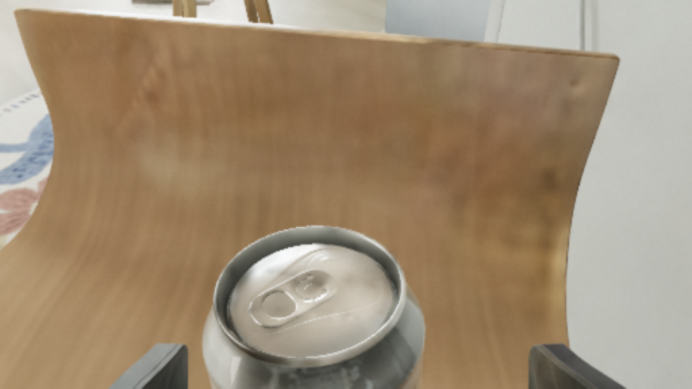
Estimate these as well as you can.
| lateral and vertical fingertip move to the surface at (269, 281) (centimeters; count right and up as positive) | (-2.6, 2.0) |
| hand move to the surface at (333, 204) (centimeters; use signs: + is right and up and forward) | (-1.2, 3.3, 20.2) |
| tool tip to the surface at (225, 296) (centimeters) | 4.3 |
